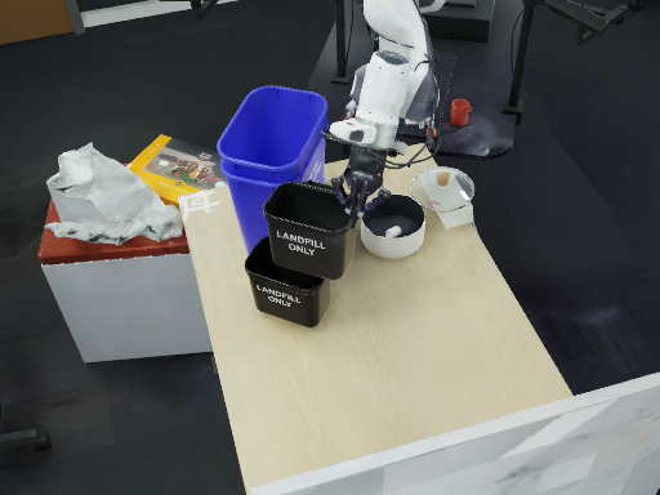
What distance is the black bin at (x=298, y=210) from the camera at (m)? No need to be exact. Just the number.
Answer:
1.8
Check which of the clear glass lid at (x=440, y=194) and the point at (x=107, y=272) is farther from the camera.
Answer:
point at (x=107, y=272)
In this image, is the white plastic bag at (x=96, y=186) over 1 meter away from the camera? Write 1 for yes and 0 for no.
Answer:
1
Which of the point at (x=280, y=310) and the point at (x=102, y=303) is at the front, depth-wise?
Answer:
point at (x=280, y=310)
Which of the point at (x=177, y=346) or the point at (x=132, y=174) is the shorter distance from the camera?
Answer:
point at (x=132, y=174)
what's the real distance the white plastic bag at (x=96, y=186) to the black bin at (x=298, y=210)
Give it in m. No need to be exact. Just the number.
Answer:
0.7
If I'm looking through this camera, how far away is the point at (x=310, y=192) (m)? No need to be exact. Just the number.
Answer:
1.7
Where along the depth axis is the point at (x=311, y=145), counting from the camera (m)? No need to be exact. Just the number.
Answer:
1.8
